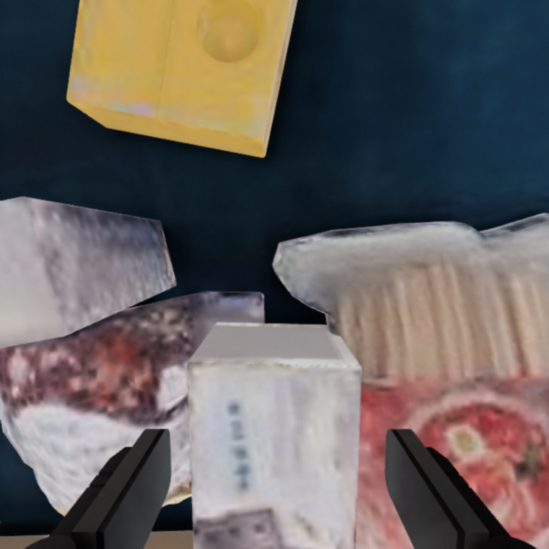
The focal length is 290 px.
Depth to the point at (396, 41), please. 4.9in.
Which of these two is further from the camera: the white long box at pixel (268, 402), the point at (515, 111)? The point at (515, 111).
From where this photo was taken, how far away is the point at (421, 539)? 2.9in.
